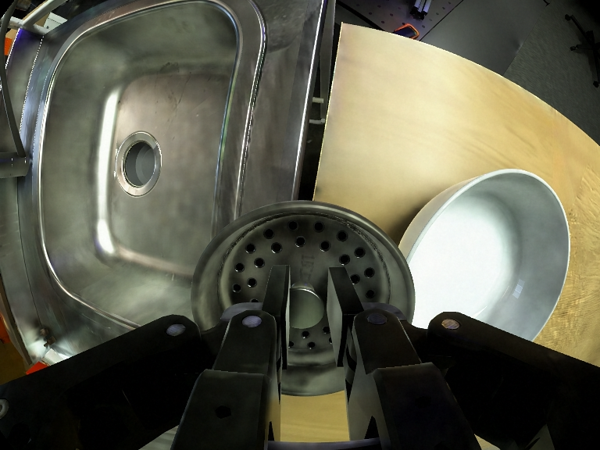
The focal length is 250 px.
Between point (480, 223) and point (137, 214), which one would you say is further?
point (137, 214)

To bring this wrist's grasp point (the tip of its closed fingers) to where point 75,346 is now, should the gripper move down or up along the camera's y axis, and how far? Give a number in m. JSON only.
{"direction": "down", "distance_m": 0.206}

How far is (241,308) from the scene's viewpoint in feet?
0.231

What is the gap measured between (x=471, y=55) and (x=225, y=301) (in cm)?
51.2

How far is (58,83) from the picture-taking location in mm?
218

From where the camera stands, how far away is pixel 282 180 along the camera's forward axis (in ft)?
0.694

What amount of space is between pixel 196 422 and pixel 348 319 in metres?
0.049

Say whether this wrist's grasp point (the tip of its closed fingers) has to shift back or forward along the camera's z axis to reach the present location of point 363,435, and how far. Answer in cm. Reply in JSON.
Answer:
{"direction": "back", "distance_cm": 6.9}

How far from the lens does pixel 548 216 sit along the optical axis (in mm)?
137

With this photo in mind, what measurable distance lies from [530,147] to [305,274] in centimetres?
27.7

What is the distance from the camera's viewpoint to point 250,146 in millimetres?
208

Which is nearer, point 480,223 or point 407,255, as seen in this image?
point 407,255

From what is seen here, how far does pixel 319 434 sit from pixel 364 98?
1.373 feet

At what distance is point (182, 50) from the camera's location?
0.302 m

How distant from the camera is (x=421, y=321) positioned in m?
0.206

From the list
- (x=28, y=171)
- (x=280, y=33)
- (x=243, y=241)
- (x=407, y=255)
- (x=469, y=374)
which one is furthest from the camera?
(x=28, y=171)

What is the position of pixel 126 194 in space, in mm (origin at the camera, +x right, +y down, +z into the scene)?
(-324, -56, 387)

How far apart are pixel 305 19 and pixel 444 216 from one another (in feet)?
0.722

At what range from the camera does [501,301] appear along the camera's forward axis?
0.631 ft

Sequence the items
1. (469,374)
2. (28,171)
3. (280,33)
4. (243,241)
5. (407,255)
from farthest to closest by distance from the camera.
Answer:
(28,171) > (280,33) > (407,255) > (243,241) > (469,374)

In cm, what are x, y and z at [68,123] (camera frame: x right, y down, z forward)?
(-39.3, -17.3, 27.0)

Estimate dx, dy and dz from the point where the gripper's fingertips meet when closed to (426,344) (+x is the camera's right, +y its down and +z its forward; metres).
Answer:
(0.028, 0.003, -0.051)

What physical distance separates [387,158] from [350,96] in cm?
6.1

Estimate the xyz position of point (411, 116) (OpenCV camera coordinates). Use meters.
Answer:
(0.096, -0.094, 0.188)

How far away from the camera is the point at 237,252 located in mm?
100

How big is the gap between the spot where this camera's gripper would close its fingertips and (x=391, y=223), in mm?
133

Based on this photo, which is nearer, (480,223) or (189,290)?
(480,223)
